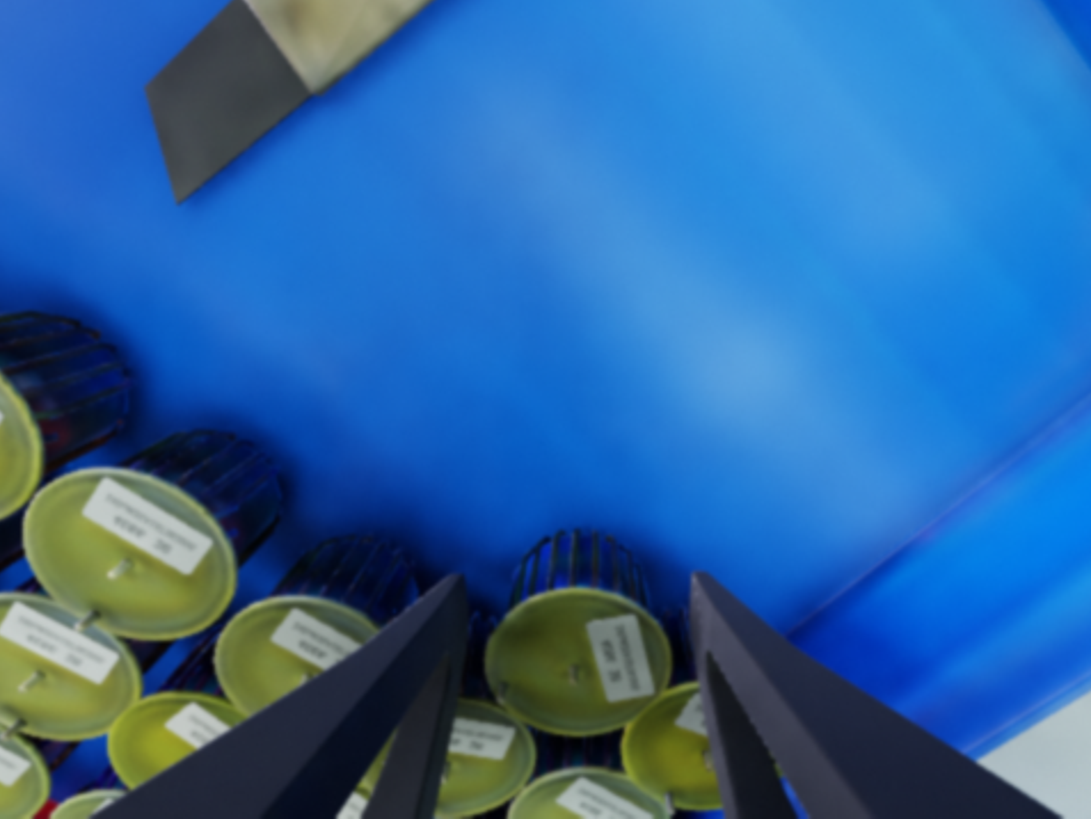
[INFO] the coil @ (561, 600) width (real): 3.3 centimeters
